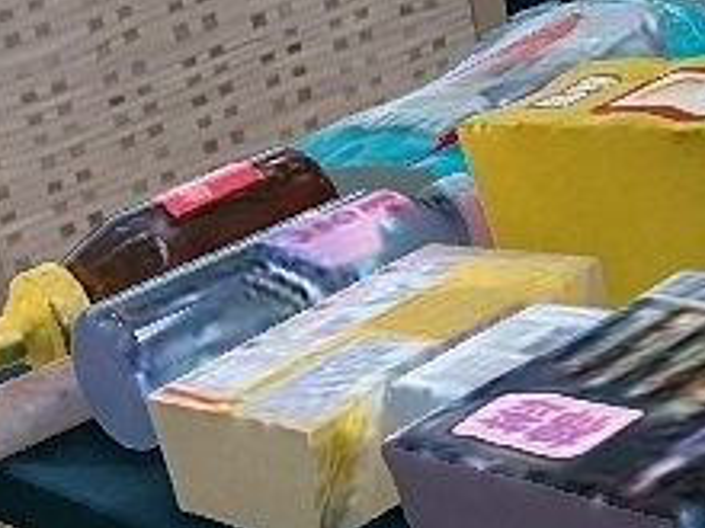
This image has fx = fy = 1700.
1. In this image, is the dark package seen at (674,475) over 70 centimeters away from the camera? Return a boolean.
False
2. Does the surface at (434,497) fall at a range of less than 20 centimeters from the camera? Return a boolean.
False
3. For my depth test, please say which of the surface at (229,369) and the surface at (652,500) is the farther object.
The surface at (229,369)
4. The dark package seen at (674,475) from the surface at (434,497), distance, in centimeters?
Approximately 6.6 centimeters
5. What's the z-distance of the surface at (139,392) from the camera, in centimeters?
Approximately 55.0 centimeters
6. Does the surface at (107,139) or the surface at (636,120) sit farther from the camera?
The surface at (107,139)
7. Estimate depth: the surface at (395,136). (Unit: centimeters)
Approximately 71.5 centimeters
